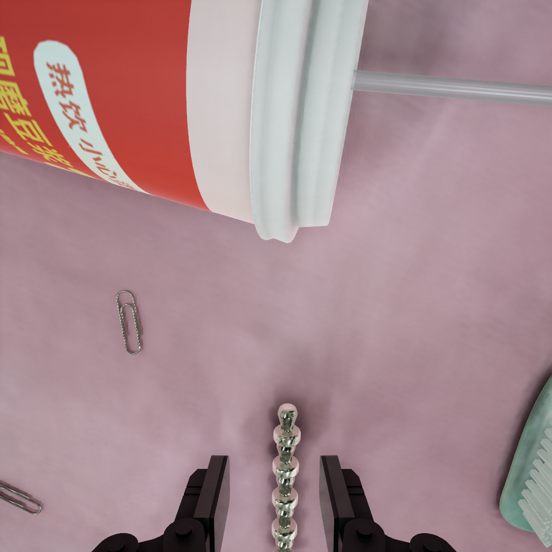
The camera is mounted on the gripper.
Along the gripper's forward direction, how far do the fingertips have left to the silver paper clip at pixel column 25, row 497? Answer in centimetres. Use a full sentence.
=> The fingertips would come level with the silver paper clip at pixel column 25, row 497 after a forward move of 2.6 cm.
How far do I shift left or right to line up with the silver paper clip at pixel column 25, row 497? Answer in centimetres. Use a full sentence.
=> For the fingers to line up with the silver paper clip at pixel column 25, row 497, the hand should shift 11.6 cm left.
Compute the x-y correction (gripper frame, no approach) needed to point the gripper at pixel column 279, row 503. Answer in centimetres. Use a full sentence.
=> To line the gripper up with pixel column 279, row 503 in its own frame, it should move 0.2 cm right and 1.9 cm down.
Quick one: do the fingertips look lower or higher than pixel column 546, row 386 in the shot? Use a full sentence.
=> In the shot, the fingertips appear lower than pixel column 546, row 386.
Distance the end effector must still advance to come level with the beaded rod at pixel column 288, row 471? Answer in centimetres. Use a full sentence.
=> The approach depth from the fingertips to the beaded rod at pixel column 288, row 471 is about 1.2 cm.
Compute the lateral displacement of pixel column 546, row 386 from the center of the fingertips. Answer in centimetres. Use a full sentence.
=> I need to move sideways to line up with pixel column 546, row 386, and the move is 11.5 cm right.
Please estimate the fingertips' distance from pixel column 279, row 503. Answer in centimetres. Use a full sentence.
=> From the fingertips, the distance to pixel column 279, row 503 comes to 2.3 cm.
